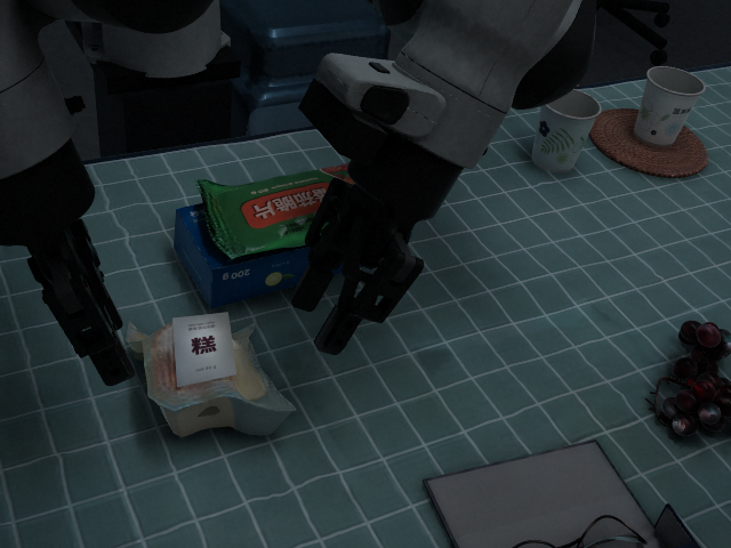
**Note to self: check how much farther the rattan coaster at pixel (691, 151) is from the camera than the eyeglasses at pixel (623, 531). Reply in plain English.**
by 46.7 cm

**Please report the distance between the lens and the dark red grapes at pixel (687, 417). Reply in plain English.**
That's 72.4 cm.

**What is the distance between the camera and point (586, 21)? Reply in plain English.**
Depth: 67.7 cm.

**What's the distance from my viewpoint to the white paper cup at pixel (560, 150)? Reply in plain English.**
100.8 cm from the camera.

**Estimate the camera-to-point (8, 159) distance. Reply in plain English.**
Somewhere near 49.0 cm.

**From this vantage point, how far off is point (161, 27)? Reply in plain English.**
Maybe 47.6 cm.

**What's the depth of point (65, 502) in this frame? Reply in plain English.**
The depth is 61.4 cm.

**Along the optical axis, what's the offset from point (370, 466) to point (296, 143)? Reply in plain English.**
by 33.2 cm

